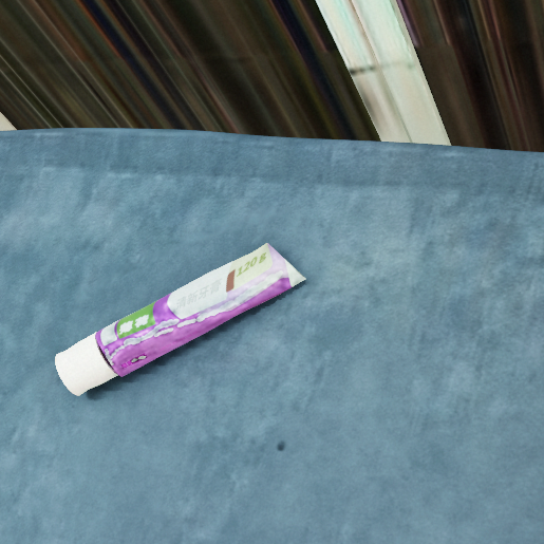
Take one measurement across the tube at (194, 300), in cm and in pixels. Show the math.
Real span ≈ 3.5 cm
Endpoints: (186, 284), (210, 330)
Span in the image = √((210 − 186)² + (330 − 284)²) = 52 px
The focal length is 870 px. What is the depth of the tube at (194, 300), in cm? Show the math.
Distance from the camera = focal length × real span / span in the image = 870 × 3.5 / 52 = 58.6 cm
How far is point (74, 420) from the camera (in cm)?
58.4
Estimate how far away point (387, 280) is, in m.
0.534
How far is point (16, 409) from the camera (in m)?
0.613
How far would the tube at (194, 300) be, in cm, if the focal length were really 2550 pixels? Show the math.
Distance from the camera = focal length × real span / span in the image = 2550 × 3.5 / 52 = 171.6 cm
